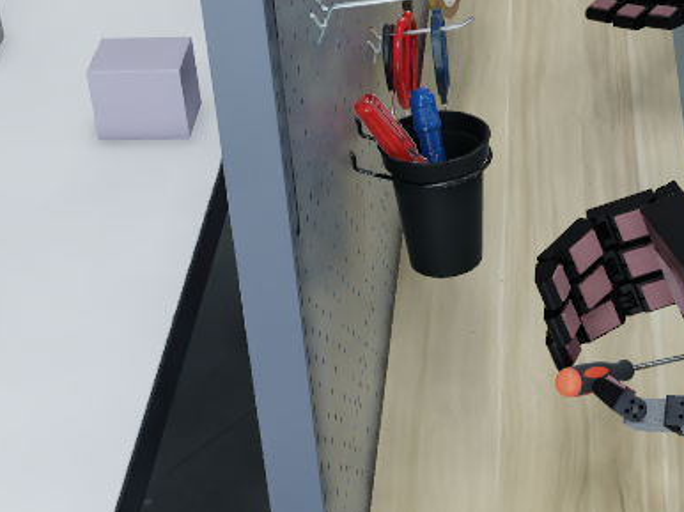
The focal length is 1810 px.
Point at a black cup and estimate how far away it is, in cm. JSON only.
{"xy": [442, 224], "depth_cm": 147.0}
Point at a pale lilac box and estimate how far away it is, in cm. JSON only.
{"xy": [151, 84], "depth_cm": 173.7}
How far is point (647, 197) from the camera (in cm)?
145.1
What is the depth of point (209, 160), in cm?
173.8
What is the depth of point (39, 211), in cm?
167.5
